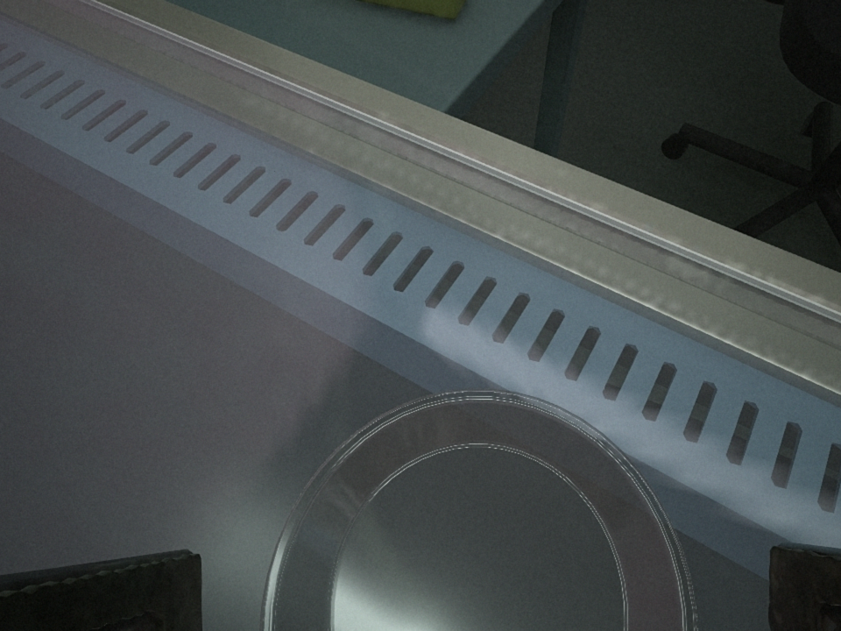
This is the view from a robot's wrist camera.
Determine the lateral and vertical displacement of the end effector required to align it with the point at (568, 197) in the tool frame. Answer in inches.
Go 1.1 in right and 3.3 in up.
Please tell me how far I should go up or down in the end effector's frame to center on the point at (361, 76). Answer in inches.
Move the gripper 8.3 in up.
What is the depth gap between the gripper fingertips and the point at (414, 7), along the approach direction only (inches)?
12.1 in more.
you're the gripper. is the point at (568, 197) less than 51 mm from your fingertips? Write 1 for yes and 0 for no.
0
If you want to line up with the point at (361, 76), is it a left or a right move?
Left.
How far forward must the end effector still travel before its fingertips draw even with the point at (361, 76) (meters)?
Close to 0.274 m.
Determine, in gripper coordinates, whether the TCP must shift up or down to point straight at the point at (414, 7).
Shift up.
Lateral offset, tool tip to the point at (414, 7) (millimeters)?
50 mm left, roughly.
